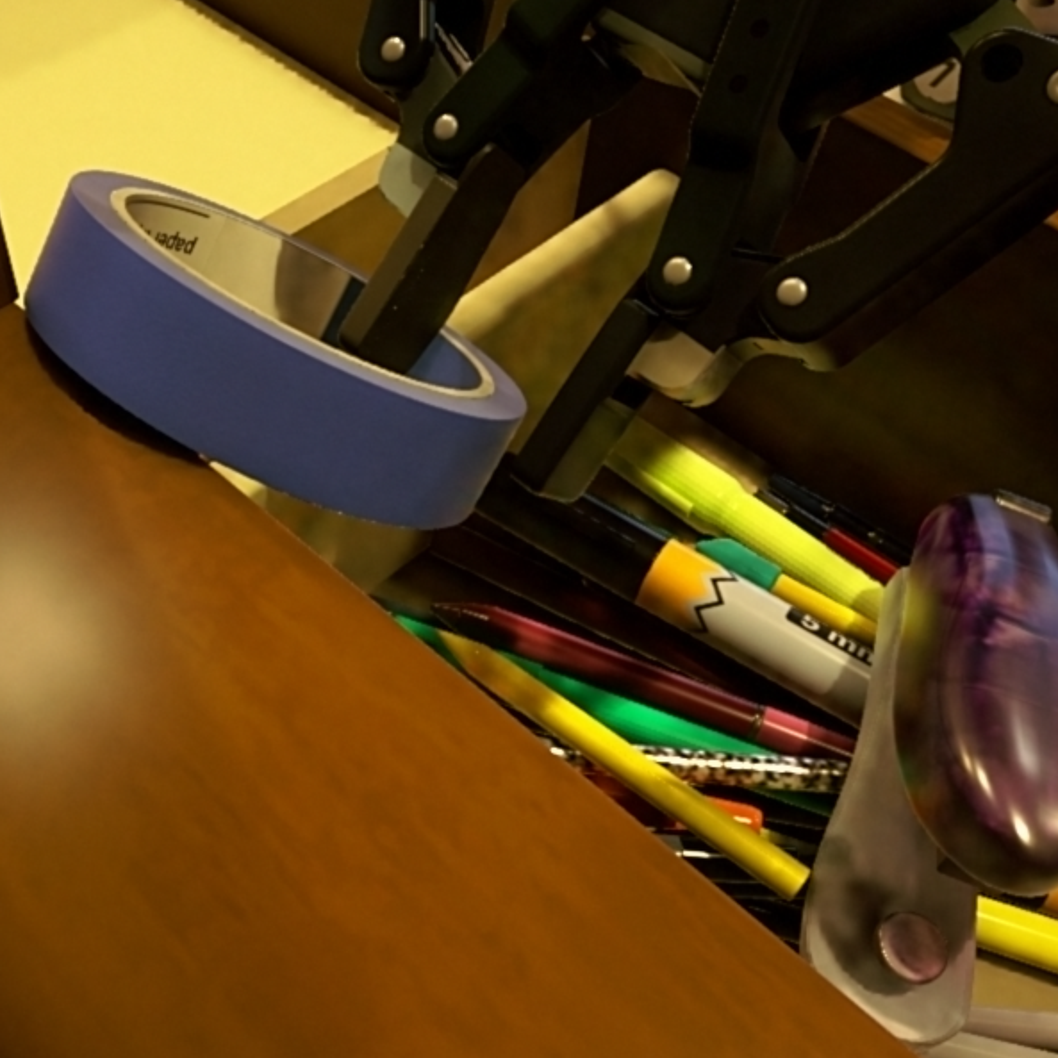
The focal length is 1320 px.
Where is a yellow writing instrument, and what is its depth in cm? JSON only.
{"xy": [584, 735], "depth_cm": 29.4}
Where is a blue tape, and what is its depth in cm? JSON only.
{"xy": [256, 311], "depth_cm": 21.9}
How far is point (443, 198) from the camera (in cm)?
24.0
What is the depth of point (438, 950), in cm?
17.3
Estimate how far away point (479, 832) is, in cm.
18.3
